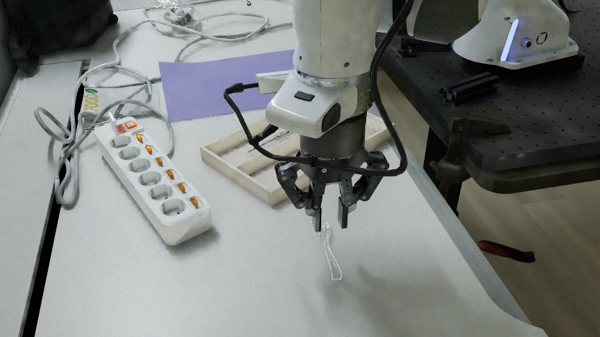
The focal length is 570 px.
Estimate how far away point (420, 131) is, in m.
2.388
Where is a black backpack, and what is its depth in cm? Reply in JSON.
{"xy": [46, 12], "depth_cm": 134.3}
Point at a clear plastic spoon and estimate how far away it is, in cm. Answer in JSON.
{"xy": [325, 227], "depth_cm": 81.8}
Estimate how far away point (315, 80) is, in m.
0.575
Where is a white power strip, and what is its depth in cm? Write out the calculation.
Location: (125, 153)
Opposite edges: (129, 191), (171, 160)
Apparent size = √((171 - 129)² + (191 - 160)²) = 52 px
Real size ≈ 8.3 cm
Depth = focal length · real size / apparent size = 570 · 8.3 / 52 = 91.0 cm
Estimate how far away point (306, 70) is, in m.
0.577
